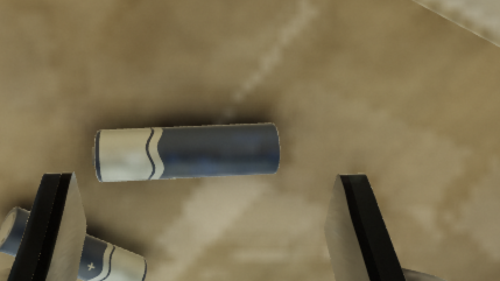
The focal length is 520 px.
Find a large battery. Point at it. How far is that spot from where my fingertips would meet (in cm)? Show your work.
Where the fingertips would meet: pixel (204, 184), depth ≈ 13.1 cm
Large battery: pixel (166, 150), depth ≈ 13.5 cm
Ahead = object depth − fingertip depth = 13.5 − 13.1 = 0.4 cm
Right of the fingertips ≈ -1.0 cm
Down from the fingertips ≈ -0.8 cm
Straight-line distance = √(ahead² + right² + down²) = √(0.4² + (-1.0)² + (-0.8)²) = 1.3 cm
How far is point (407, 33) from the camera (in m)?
0.130
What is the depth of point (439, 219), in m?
0.185
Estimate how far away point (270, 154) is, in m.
0.136
